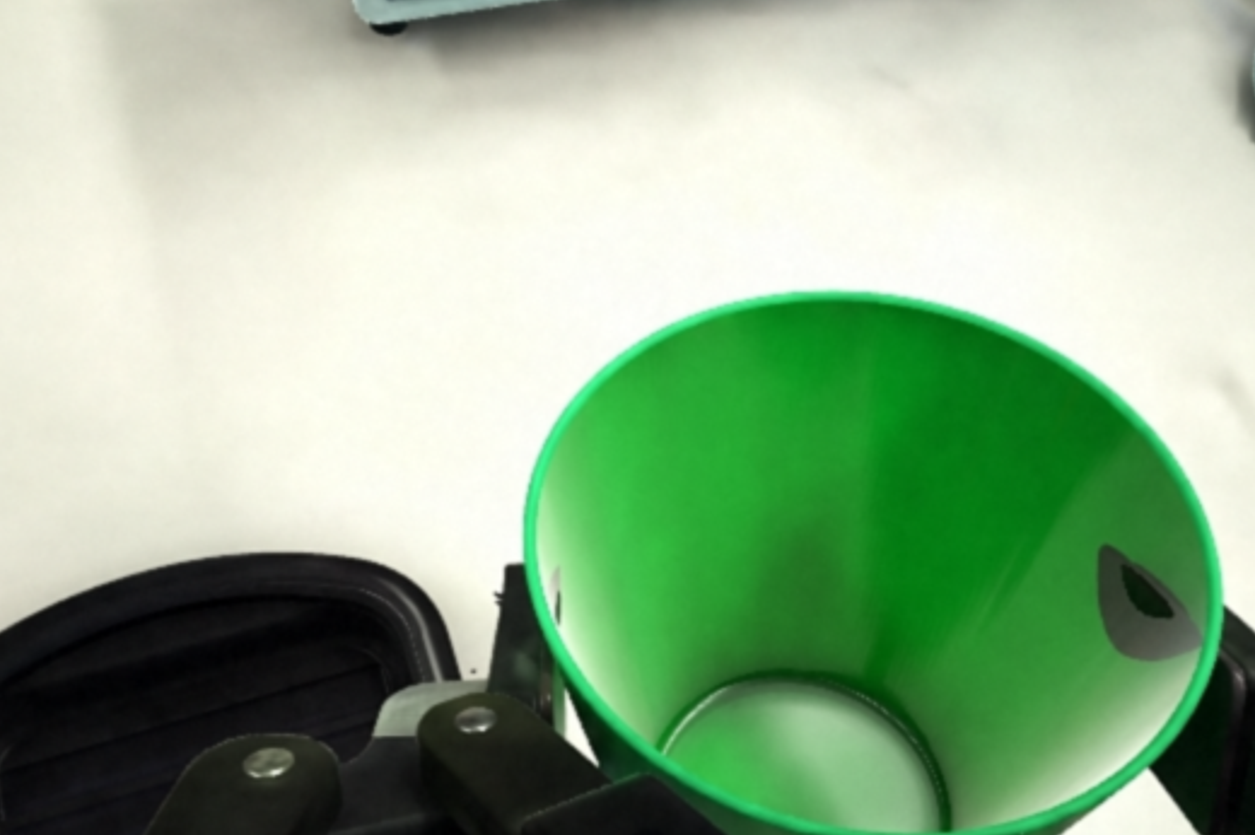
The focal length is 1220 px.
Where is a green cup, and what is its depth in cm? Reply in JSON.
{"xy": [877, 681], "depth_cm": 20.7}
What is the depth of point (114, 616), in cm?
34.7
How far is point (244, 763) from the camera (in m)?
0.111
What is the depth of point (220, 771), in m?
0.111
